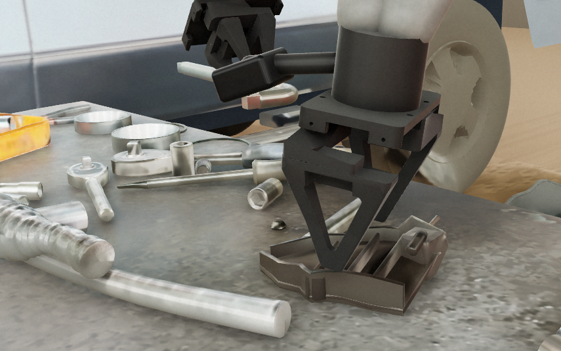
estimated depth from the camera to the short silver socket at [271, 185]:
69 centimetres
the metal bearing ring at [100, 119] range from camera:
104 centimetres
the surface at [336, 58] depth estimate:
47 centimetres
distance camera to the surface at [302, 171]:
44 centimetres
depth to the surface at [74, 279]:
53 centimetres
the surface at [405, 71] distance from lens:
45 centimetres
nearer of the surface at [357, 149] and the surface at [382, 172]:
The surface at [382, 172]
